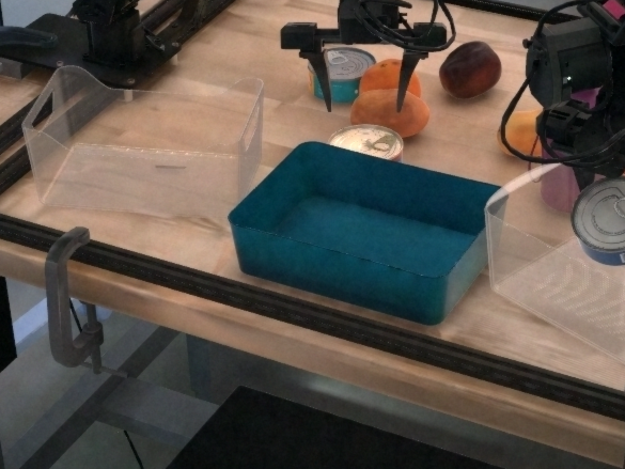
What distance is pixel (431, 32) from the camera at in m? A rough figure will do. 1.9m.
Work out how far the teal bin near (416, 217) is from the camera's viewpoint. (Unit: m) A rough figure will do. 1.9m.
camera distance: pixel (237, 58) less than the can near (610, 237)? No.
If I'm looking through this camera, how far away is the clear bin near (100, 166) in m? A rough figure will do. 1.9m.
